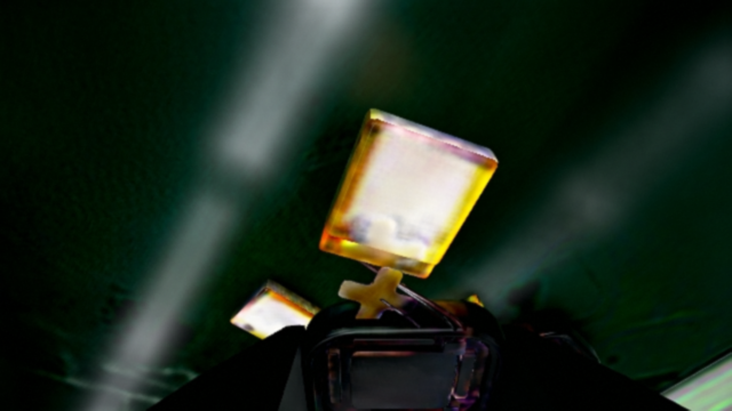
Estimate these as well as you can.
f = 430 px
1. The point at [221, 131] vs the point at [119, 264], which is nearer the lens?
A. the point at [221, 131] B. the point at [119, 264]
A
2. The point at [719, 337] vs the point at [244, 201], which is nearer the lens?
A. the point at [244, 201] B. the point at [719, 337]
A
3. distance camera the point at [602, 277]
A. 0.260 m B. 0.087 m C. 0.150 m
C
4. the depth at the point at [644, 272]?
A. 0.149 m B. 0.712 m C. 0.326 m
A
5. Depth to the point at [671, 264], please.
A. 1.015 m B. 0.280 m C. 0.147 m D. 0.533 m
C
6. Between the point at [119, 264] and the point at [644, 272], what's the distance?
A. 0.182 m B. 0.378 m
A
